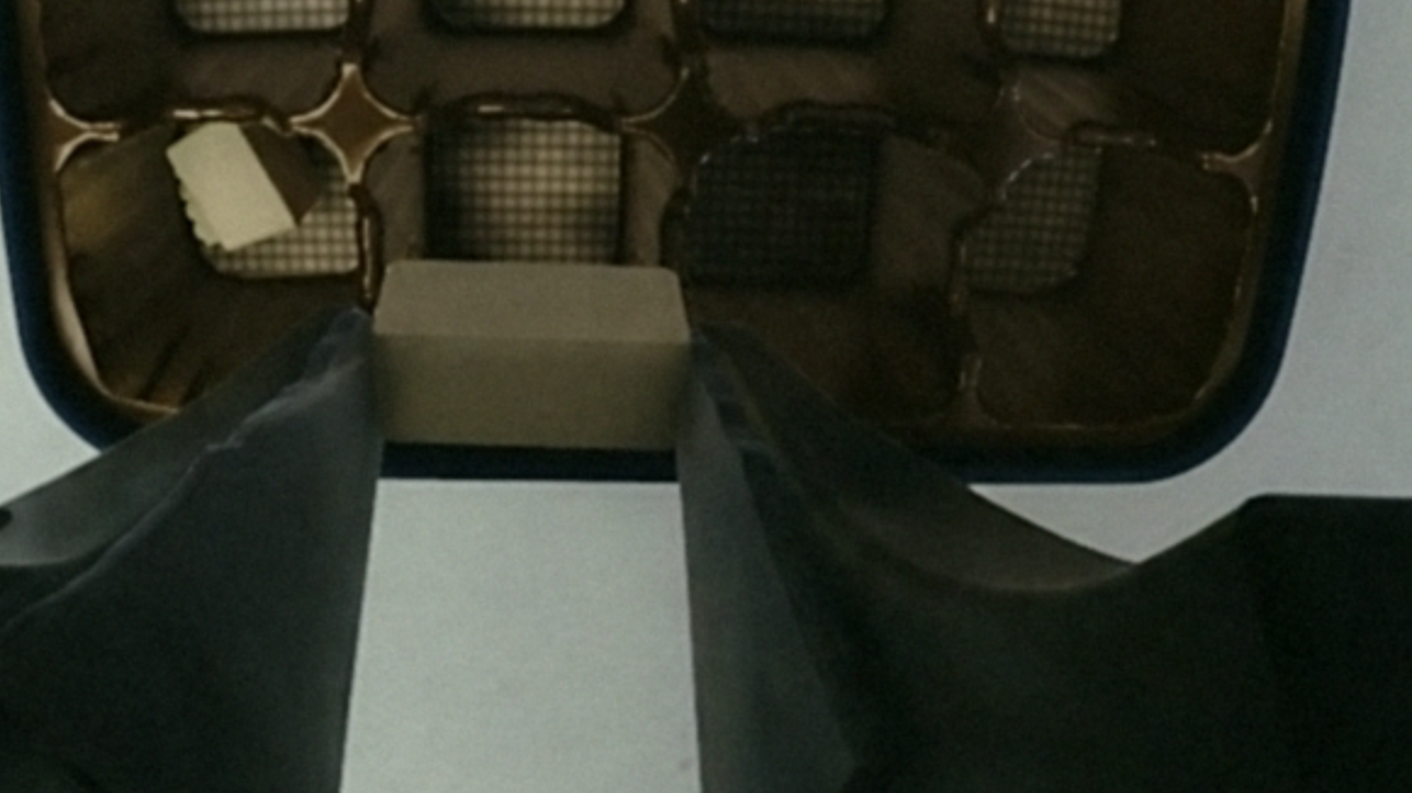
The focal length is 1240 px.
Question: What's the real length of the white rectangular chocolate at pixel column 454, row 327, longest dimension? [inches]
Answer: Best guess, 1.4 in.

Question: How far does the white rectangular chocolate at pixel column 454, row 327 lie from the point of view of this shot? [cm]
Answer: 14.0 cm.

